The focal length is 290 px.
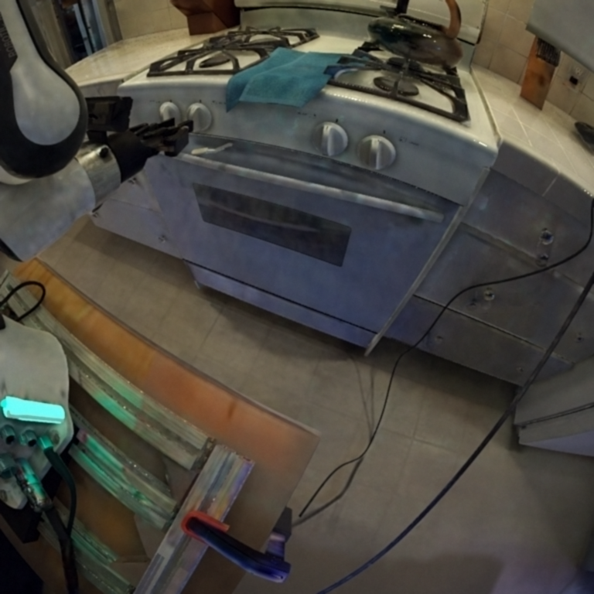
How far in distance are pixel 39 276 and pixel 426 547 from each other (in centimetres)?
140.6

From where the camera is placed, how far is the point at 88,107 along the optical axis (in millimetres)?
240

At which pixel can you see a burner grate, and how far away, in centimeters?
(155,69), 45.3 centimeters

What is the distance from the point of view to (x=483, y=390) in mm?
1035

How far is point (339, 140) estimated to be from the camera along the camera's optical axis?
0.396m

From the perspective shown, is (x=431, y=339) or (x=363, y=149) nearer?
(x=363, y=149)

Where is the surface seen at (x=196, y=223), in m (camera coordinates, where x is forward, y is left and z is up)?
(0.767, 0.281, 0.205)

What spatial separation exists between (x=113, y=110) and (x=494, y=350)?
3.642ft

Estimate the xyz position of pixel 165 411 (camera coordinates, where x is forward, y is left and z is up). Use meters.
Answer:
(0.245, 0.125, -0.109)

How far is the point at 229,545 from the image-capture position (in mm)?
169

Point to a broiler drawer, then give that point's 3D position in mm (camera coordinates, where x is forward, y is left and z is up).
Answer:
[237,291], at (1027, 214, 18)

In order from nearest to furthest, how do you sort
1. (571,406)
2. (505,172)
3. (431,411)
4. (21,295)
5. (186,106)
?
(21,295)
(505,172)
(186,106)
(571,406)
(431,411)

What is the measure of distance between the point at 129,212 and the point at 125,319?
1.571ft

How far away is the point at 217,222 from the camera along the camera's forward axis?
2.372ft

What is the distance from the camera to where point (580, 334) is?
556 mm

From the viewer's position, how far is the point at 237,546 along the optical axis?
0.171 meters

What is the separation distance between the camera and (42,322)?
0.921 ft

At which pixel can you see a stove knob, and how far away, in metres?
[201,110], 0.431 metres

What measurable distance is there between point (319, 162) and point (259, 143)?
0.111 m

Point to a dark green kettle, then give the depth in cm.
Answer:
(435, 49), 38.9 cm

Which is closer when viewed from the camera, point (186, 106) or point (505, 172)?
point (505, 172)
